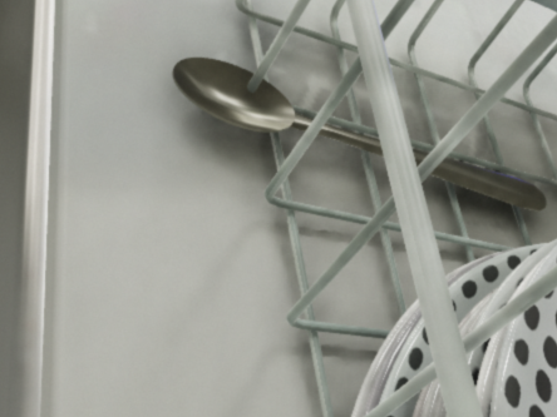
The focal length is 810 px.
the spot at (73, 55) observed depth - 27.2 cm
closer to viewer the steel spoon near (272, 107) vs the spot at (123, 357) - The spot at (123, 357)
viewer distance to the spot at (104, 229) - 23.7 cm
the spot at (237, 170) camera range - 27.3 cm
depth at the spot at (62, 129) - 25.4 cm
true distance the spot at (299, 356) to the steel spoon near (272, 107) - 9.0 cm
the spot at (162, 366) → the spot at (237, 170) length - 8.0 cm
